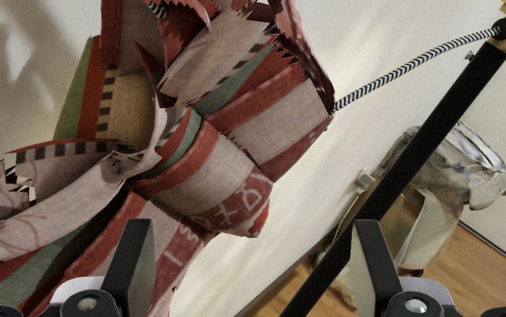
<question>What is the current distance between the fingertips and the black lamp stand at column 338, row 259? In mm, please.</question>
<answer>About 303 millimeters straight-line.</answer>
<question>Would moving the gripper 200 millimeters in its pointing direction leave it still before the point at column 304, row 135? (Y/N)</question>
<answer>N</answer>
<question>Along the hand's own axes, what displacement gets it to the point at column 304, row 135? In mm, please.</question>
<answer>The gripper should go 27 millimeters right, 12 millimeters down and 122 millimeters forward.</answer>
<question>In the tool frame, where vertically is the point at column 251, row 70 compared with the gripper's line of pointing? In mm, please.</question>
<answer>Just 26 millimeters up.</answer>
